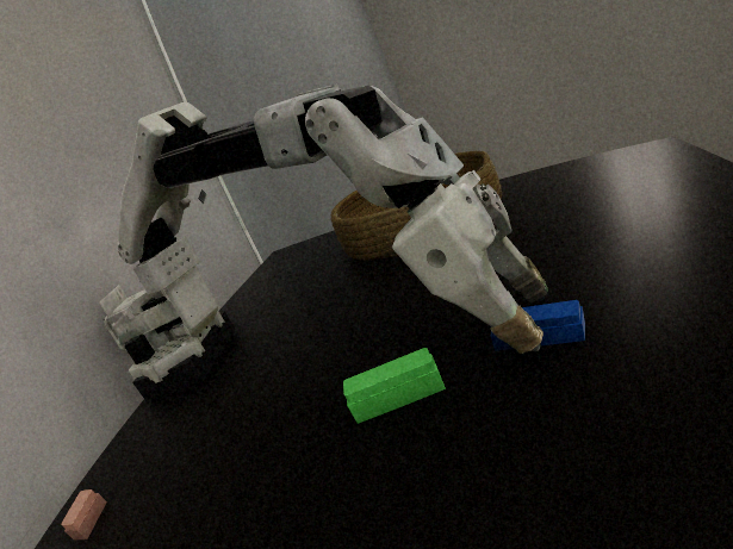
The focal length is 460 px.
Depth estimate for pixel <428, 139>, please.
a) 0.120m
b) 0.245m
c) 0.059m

b) 0.245m

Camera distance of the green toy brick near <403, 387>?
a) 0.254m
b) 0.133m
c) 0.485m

a) 0.254m

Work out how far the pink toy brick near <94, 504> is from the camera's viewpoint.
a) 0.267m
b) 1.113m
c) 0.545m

a) 0.267m

